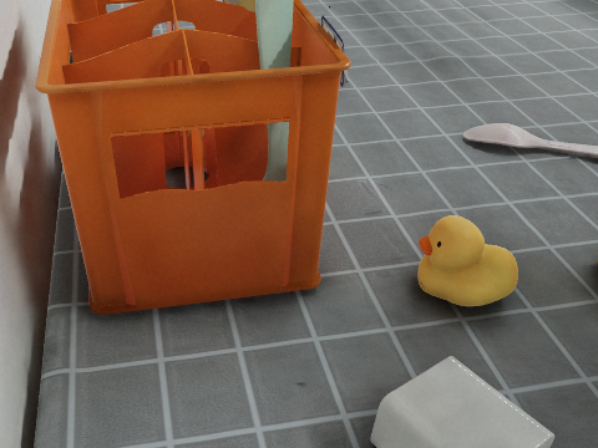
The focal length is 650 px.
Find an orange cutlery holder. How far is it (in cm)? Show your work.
Position in the image: (140, 249)
Endpoints: (61, 157), (331, 157)
Size in the image = 331 - 61 = 270 px
True size ≈ 12.4 cm
Distance = focal length × true size / size in the image = 650 × 12.4 / 270 = 29.9 cm
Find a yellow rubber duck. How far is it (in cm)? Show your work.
Position in the image: (461, 255)
Endpoints: (422, 236), (502, 298)
Size in the image = √((502 - 422)² + (298 - 236)²) = 101 px
True size ≈ 5.0 cm
Distance = focal length × true size / size in the image = 650 × 5.0 / 101 = 32.2 cm
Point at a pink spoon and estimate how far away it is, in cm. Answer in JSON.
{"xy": [520, 141], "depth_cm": 47.1}
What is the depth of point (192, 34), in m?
0.328
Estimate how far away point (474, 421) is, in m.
0.250
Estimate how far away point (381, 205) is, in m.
0.421
